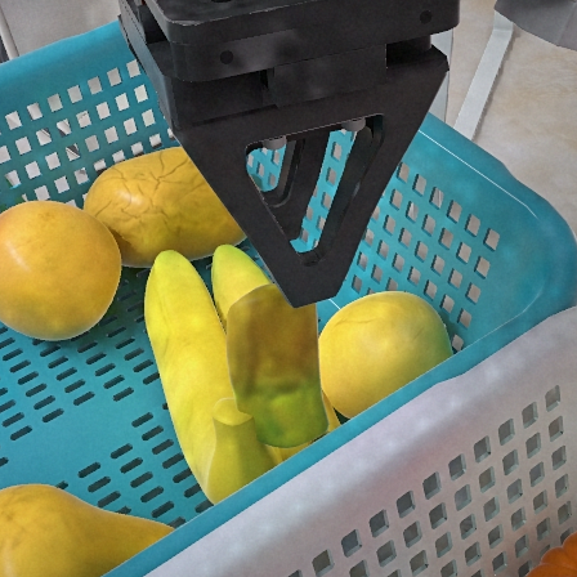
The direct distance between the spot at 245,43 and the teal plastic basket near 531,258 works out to 18.6 centimetres.
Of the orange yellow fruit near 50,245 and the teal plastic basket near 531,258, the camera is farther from the orange yellow fruit.
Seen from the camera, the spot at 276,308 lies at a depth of 30.6 centimetres.
